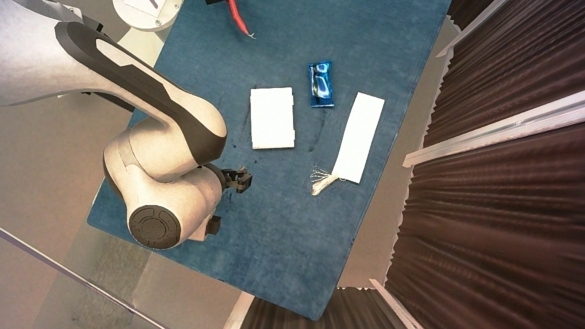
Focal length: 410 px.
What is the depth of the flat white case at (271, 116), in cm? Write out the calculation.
Actual size ≈ 13.9 cm
Endpoints: (271, 88), (273, 147)
Apparent size = sqrt((273 - 271)^2 + (147 - 88)^2) = 59 px
Distance from the camera = focal length * actual size / apparent size = 410 * 13.9 / 59 = 96.6 cm
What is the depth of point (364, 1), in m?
0.98
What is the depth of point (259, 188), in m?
0.95
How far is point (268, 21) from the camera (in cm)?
98.2
